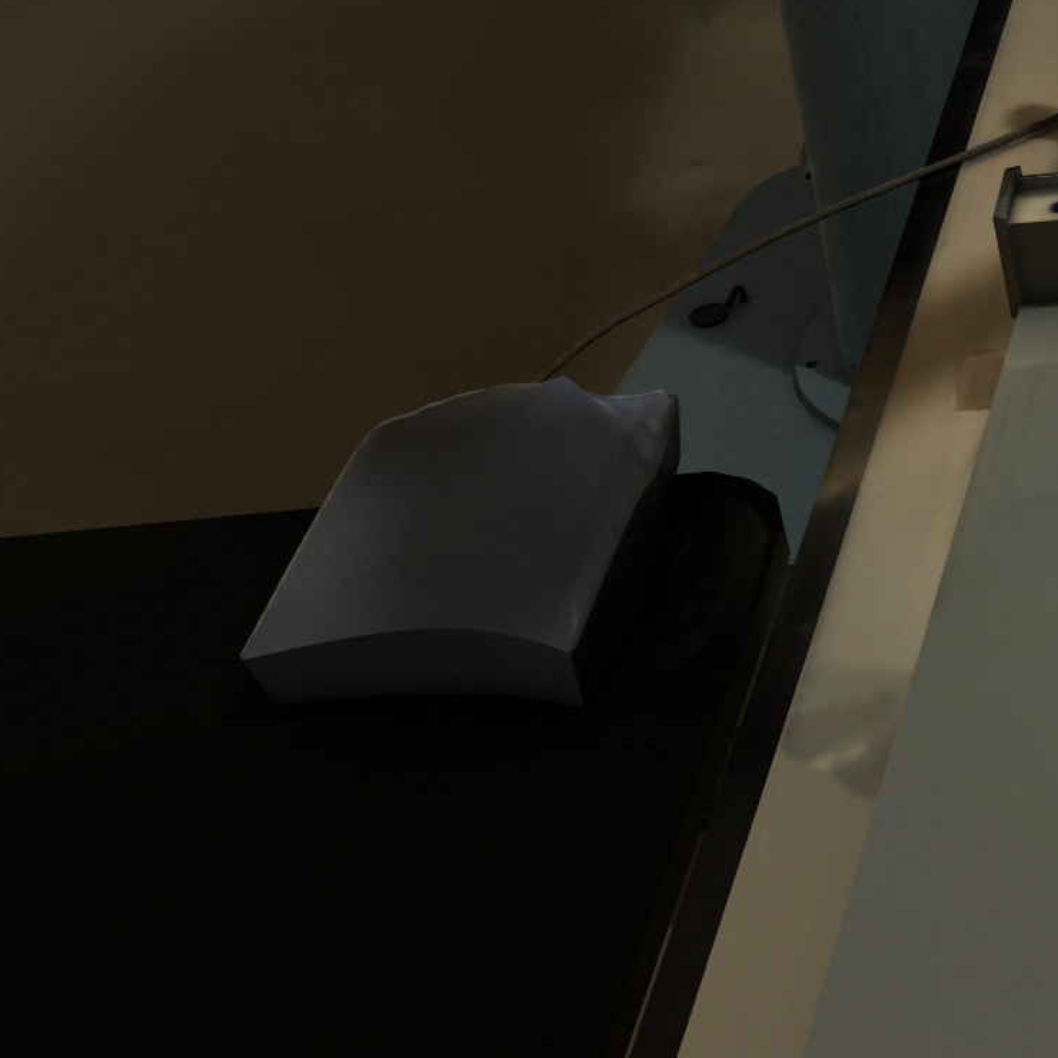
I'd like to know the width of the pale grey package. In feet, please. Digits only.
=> 0.5
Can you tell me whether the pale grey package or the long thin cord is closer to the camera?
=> pale grey package
